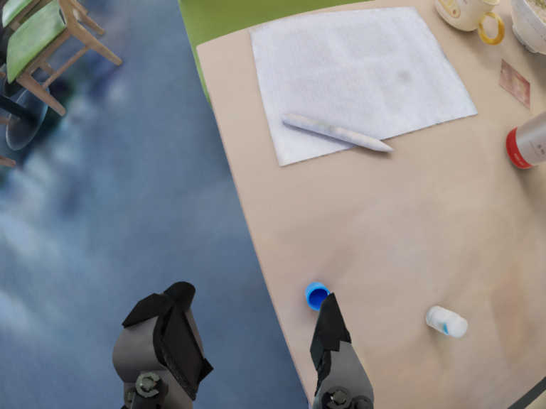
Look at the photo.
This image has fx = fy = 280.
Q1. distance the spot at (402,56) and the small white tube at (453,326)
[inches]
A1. 13.8 inches

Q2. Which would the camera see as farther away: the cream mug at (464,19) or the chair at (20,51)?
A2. The chair

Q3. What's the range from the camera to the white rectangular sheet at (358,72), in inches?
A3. 12.8 inches

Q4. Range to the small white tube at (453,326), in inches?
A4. 8.8 inches

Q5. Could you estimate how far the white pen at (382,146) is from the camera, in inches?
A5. 11.8 inches

